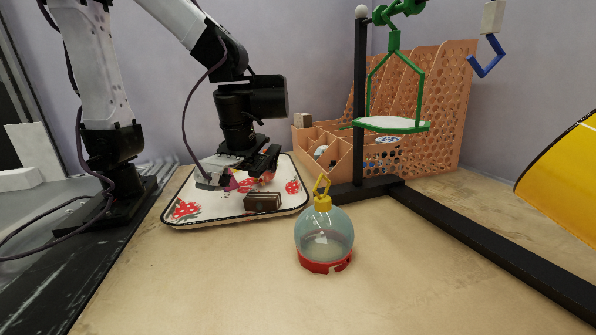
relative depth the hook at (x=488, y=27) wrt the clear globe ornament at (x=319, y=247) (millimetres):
-79
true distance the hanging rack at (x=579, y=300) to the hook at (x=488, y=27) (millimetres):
264
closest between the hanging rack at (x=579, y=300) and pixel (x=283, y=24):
hanging rack at (x=579, y=300)
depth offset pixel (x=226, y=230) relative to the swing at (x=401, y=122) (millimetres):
66
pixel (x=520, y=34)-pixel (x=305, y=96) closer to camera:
pixel (x=520, y=34)
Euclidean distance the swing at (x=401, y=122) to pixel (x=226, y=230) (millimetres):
315
